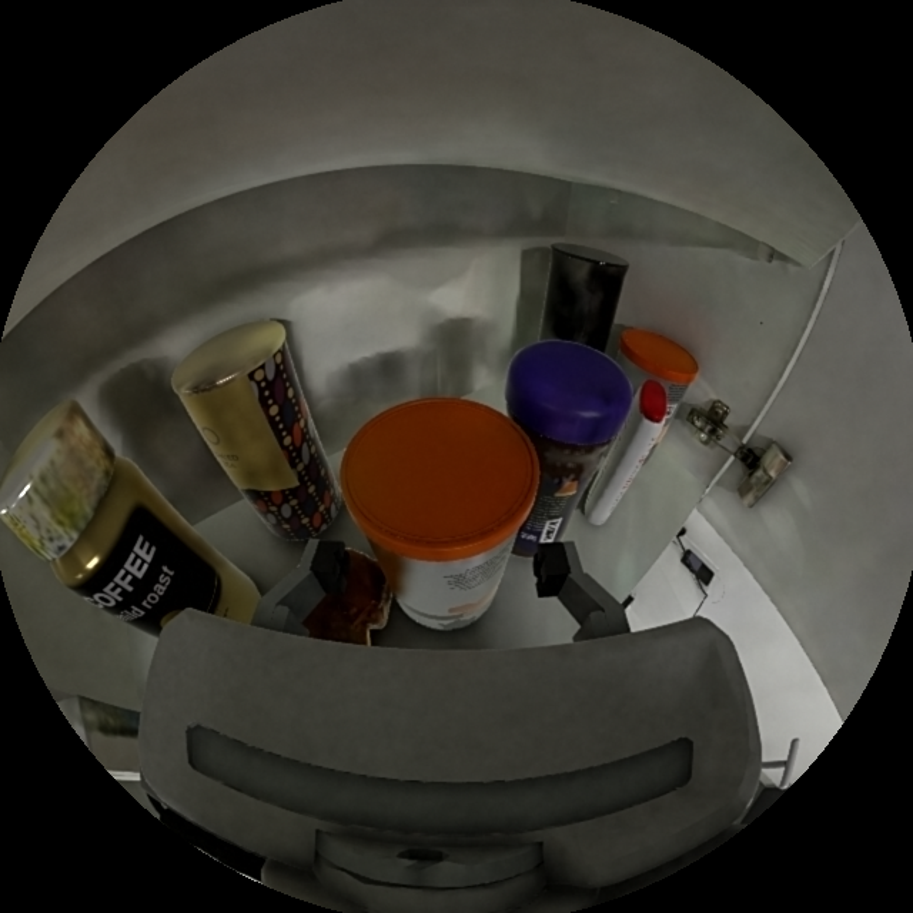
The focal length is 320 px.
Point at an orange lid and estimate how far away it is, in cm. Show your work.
Location: (427, 482)
Edge pixels: (339, 479), (538, 479)
Apparent span = 538 - 339 = 199 px
True span: about 7.3 cm
Distance from the camera = focal length * true span / apparent span = 320 * 7.3 / 199 = 11.7 cm
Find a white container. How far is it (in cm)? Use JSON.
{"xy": [621, 468], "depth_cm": 19.9}
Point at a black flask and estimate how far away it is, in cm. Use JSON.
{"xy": [572, 314], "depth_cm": 24.2}
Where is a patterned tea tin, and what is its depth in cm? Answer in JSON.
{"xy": [283, 437], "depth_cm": 17.2}
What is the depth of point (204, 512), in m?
0.237
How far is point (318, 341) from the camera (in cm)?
22.1
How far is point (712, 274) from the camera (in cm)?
18.2
